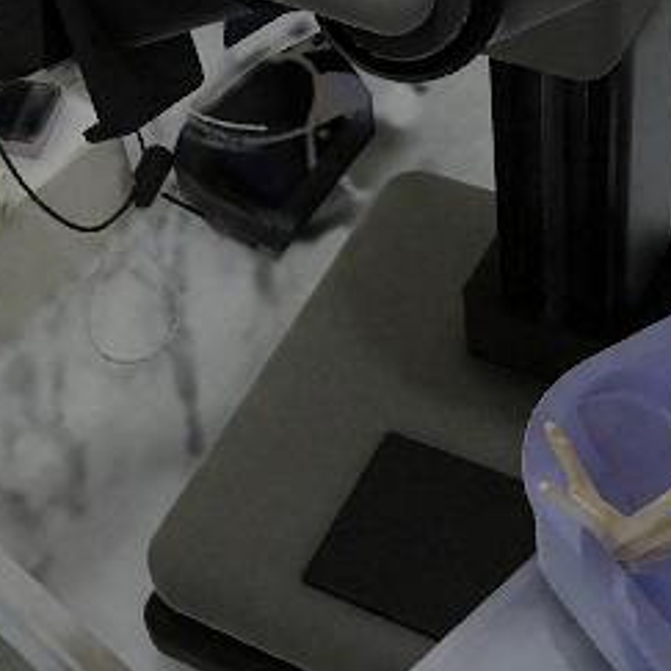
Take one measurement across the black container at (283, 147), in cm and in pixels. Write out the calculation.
Physical size: about 15.8 cm
Edge pixels: (226, 90), (329, 193)
Size in pixels = sqrt((329 - 226)^2 + (193 - 90)^2) = 146 px
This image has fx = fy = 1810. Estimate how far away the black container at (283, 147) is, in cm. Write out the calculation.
Depth = focal length * physical size / size in pixels = 1810 * 15.8 / 146 = 195.9 cm
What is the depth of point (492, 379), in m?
1.448
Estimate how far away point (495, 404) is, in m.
1.431
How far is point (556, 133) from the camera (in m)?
1.219
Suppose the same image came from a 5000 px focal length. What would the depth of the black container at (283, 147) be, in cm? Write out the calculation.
Depth = focal length * physical size / size in pixels = 5000 * 15.8 / 146 = 541.1 cm
